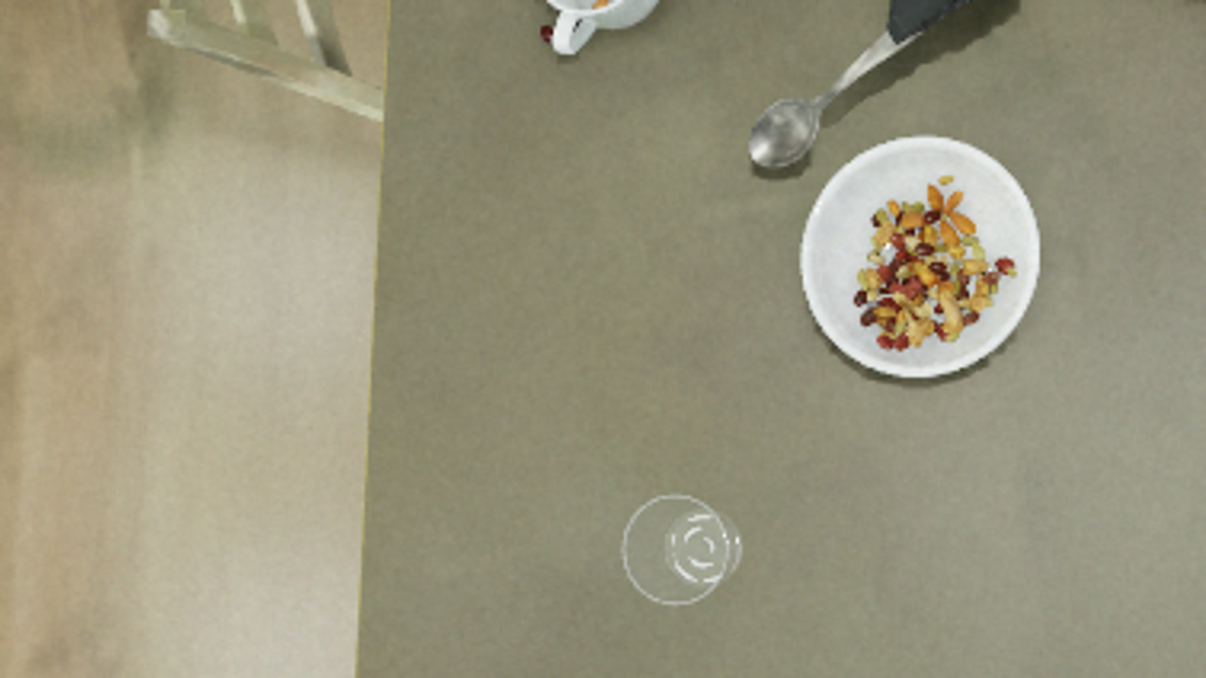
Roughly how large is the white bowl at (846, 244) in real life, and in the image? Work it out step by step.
Real span ≈ 16.4 cm
Edge pixels: (921, 137), (921, 377)
Span in pixels = 377 - 137 = 240 px
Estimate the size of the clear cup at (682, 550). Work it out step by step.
Real span ≈ 8.4 cm
Edge pixels: (623, 550), (742, 550)
Span in pixels = 742 - 623 = 119 px
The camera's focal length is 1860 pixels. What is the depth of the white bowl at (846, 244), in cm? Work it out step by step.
Depth = focal length * real span / span in pixels = 1860 * 16.4 / 240 = 127.1 cm
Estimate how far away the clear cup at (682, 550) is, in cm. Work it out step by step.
Depth = focal length * real span / span in pixels = 1860 * 8.4 / 119 = 131.3 cm
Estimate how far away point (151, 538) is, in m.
2.517
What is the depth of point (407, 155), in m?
1.444
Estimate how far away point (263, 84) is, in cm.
248.9
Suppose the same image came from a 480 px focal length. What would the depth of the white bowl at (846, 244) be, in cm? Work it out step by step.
Depth = focal length * real span / span in pixels = 480 * 16.4 / 240 = 32.8 cm
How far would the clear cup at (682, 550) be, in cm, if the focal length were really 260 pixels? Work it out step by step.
Depth = focal length * real span / span in pixels = 260 * 8.4 / 119 = 18.4 cm
